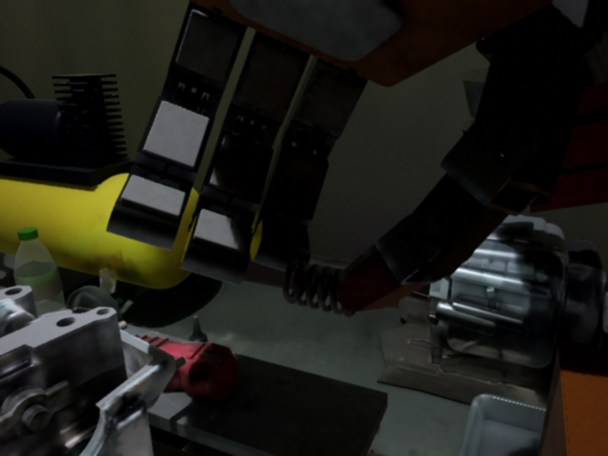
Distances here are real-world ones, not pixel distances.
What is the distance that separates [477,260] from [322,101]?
56.4 centimetres

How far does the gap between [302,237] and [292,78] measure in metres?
0.09

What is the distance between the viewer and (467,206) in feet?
0.58

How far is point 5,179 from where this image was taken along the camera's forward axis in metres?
1.09

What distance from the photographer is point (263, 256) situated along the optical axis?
253 millimetres

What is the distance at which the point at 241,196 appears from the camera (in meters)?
0.25

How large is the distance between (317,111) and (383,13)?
0.363ft

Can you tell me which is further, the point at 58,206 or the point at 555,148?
the point at 58,206

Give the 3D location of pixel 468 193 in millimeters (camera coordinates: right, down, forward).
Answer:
(61, -13, 177)

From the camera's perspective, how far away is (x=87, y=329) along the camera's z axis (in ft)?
0.72

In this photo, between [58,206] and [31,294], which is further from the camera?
[58,206]

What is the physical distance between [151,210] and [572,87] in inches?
6.82

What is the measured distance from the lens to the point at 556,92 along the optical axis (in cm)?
15.8

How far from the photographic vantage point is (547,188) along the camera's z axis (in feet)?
0.58

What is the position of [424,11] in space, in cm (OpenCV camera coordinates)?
(4.2, -7.6, 16.7)

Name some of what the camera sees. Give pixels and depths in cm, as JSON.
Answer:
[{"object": "dark coil spring", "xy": [303, 283], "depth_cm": 25.3}]

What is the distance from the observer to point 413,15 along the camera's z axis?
0.565 feet

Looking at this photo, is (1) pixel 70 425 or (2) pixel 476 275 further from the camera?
(2) pixel 476 275
